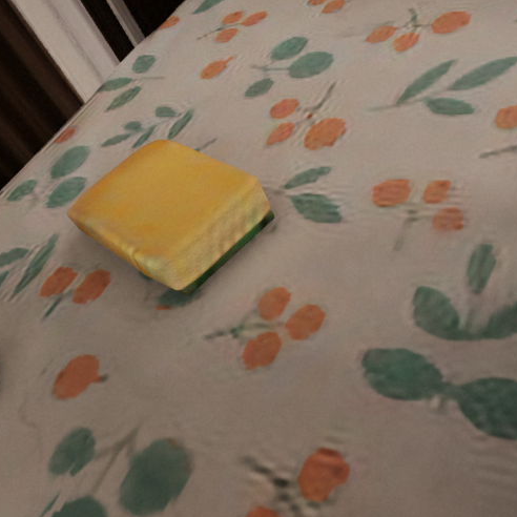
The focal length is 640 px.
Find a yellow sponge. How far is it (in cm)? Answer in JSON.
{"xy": [160, 212], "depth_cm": 33.0}
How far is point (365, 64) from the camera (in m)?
0.424
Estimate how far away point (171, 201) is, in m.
0.333
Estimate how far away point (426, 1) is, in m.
0.458
